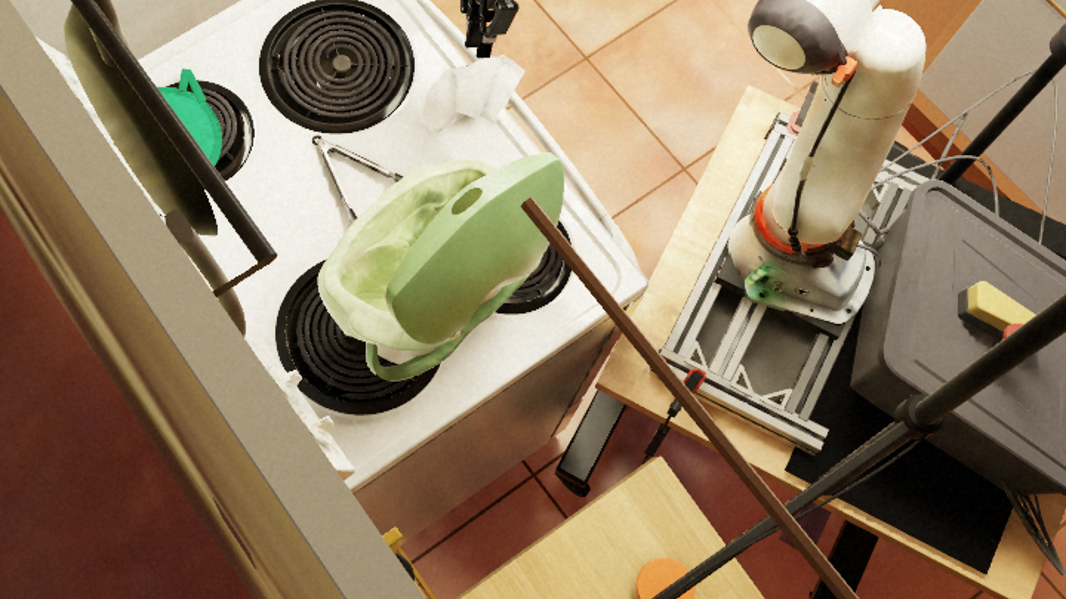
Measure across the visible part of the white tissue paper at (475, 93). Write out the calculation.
Real span ~ 14.6 cm
Endpoints: (425, 101), (516, 87)
Apparent span = sqrt((516 - 425)**2 + (101 - 87)**2) = 92 px
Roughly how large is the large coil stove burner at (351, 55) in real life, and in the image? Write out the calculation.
Real span ~ 19.1 cm
Endpoints: (296, 101), (384, 28)
Apparent span = sqrt((384 - 296)**2 + (101 - 28)**2) = 114 px
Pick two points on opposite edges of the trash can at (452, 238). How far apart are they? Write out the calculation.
Real span ~ 33.3 cm
Endpoints: (354, 337), (538, 153)
Apparent span = sqrt((538 - 354)**2 + (337 - 153)**2) = 260 px
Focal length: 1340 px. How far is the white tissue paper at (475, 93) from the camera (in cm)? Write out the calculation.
Distance = focal length * real span / apparent span = 1340 * 14.6 / 92 = 212.7 cm
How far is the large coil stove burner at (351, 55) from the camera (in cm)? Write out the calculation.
Distance = focal length * real span / apparent span = 1340 * 19.1 / 114 = 224.5 cm
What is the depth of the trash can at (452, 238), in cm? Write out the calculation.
Distance = focal length * real span / apparent span = 1340 * 33.3 / 260 = 171.6 cm
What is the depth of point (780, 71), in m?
3.151
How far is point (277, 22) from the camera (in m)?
2.154
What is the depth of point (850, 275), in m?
2.028
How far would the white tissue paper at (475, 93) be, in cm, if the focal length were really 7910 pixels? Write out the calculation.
Distance = focal length * real span / apparent span = 7910 * 14.6 / 92 = 1255.3 cm
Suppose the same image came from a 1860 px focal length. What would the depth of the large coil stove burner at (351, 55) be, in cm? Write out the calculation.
Distance = focal length * real span / apparent span = 1860 * 19.1 / 114 = 311.6 cm
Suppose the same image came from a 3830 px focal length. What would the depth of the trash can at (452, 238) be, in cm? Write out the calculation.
Distance = focal length * real span / apparent span = 3830 * 33.3 / 260 = 490.5 cm
